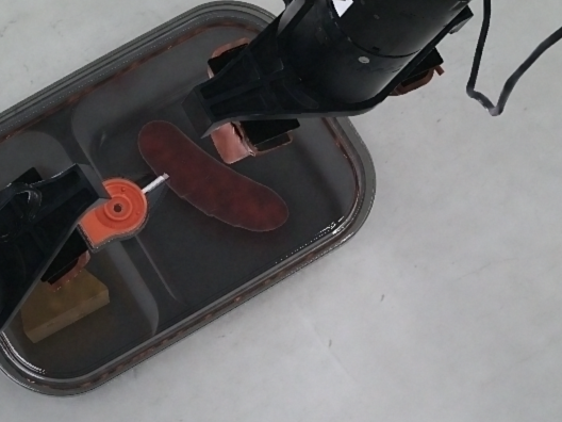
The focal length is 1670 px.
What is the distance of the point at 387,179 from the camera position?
951mm

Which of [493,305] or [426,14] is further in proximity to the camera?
[493,305]

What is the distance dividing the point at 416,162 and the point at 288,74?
6.77 inches

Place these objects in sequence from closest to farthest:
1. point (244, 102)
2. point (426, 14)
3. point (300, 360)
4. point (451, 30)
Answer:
point (426, 14) → point (244, 102) → point (451, 30) → point (300, 360)

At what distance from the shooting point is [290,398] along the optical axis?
35.94 inches

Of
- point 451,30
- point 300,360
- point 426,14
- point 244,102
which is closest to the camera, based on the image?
point 426,14

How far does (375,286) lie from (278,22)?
7.40 inches

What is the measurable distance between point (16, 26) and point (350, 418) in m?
0.300

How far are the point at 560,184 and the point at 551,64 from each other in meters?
0.074

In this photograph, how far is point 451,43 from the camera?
0.976 m

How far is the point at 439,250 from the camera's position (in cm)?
93.9

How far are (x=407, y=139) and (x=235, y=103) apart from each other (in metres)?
0.191

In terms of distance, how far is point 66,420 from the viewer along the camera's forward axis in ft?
2.974

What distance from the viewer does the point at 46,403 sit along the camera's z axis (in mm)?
909

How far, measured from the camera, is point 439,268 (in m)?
0.936

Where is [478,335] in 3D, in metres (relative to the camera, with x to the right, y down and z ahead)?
(0.110, 0.069, 0.925)

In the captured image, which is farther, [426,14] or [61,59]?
[61,59]

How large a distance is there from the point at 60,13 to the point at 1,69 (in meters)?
0.048

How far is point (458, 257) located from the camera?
36.94 inches

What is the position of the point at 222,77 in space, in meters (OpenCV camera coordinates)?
(-0.028, -0.064, 0.794)

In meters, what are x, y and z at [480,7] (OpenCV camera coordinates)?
(0.118, -0.120, 0.983)

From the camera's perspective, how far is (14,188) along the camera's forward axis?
0.705 metres

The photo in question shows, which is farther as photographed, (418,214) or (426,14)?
(418,214)
